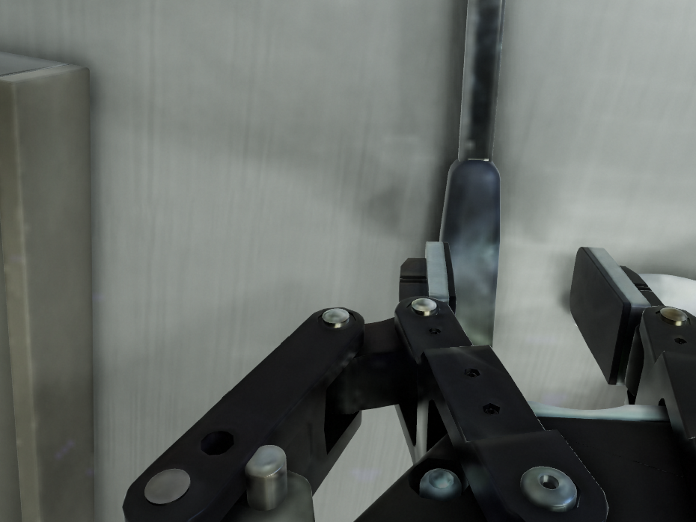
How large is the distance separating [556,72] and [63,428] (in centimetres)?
19.4

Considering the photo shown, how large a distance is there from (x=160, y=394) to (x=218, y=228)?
7.1 centimetres

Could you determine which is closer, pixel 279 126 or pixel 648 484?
pixel 648 484

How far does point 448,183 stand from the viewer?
166 mm

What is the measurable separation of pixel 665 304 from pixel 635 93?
0.07 metres

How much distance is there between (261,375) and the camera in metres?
0.10

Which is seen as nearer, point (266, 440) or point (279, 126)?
point (266, 440)

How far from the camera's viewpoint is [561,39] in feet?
0.51

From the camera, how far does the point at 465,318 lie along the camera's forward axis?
0.18 meters

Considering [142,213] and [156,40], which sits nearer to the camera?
[156,40]

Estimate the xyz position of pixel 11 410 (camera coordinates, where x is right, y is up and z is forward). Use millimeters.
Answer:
(-120, -53, 222)

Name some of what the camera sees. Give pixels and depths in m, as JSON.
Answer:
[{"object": "serving utensil", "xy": [474, 231], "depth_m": 0.166}]

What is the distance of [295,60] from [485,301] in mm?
92

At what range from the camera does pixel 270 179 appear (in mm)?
181

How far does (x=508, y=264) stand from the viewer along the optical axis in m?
0.19

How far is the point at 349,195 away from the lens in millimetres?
181

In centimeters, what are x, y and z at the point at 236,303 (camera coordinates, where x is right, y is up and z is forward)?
(-3.8, -1.4, 20.1)

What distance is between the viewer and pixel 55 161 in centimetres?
16.3
